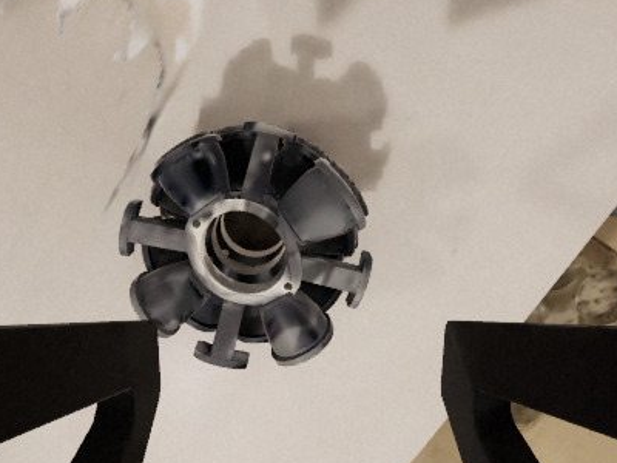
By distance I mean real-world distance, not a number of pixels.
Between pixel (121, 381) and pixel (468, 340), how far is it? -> 5.2 cm
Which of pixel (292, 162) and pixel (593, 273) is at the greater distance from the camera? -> pixel (593, 273)
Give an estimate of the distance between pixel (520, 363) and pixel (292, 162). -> 13.6 cm
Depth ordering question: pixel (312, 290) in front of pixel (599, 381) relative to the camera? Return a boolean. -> false
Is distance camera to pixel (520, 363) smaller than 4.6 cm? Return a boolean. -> false
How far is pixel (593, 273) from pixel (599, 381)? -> 100.1 cm
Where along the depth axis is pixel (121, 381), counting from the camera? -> 6.7 cm
